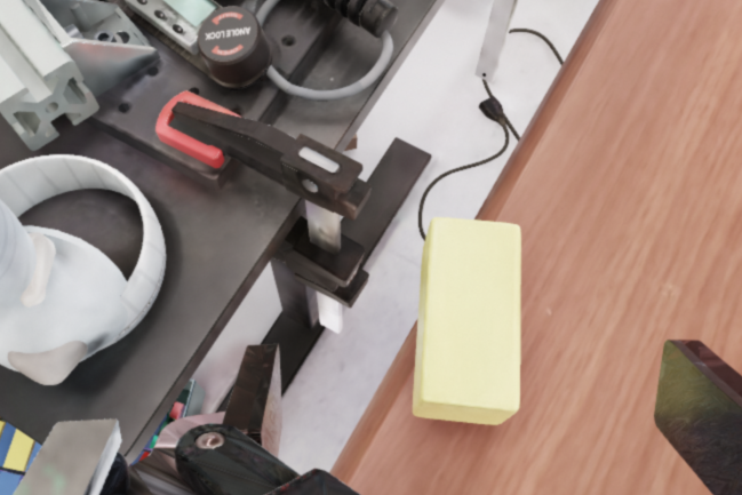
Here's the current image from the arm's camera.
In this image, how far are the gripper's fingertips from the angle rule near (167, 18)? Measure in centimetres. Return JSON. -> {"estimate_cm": 25.6}
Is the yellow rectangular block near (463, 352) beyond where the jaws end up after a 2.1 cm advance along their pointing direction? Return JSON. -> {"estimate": true}
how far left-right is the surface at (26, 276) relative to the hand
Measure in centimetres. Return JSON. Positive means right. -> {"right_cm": -14.3}
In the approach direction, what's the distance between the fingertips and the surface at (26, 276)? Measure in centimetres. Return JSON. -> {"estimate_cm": 8.0}
